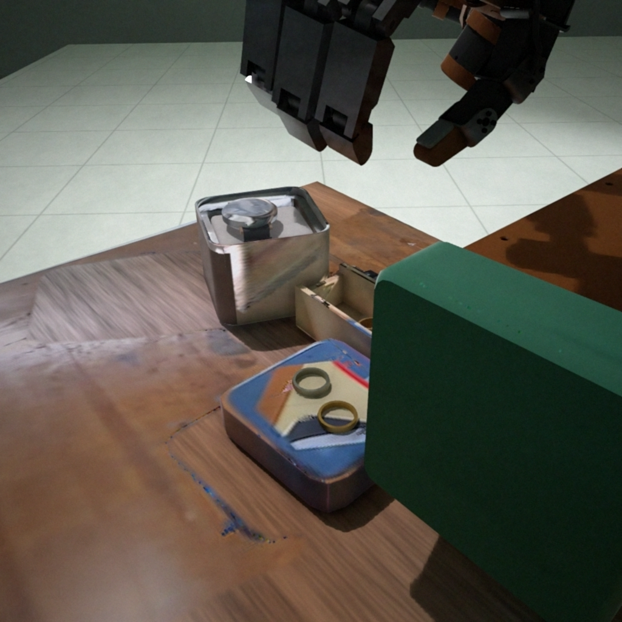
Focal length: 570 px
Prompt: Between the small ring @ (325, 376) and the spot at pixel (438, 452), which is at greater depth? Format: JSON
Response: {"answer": "small ring @ (325, 376)"}

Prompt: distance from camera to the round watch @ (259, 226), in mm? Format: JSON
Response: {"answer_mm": 405}

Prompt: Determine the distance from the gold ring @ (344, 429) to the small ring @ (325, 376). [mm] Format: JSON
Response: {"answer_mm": 42}

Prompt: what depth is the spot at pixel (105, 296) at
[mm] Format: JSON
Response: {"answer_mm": 450}

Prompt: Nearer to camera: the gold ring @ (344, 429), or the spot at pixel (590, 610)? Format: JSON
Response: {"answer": "spot at pixel (590, 610)"}

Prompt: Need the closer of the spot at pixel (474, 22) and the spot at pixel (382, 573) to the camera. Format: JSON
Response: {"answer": "spot at pixel (382, 573)"}

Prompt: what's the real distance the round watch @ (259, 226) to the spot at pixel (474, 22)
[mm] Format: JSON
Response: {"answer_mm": 367}

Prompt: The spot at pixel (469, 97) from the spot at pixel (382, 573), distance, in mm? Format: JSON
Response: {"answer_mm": 340}

